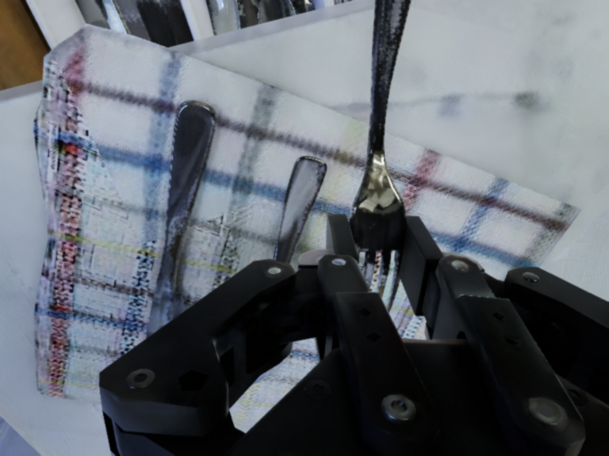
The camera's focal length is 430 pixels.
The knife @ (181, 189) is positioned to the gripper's left.
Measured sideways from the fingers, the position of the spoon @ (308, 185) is 2.4 centimeters left.
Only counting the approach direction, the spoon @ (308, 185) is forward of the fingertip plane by 6.1 centimeters.
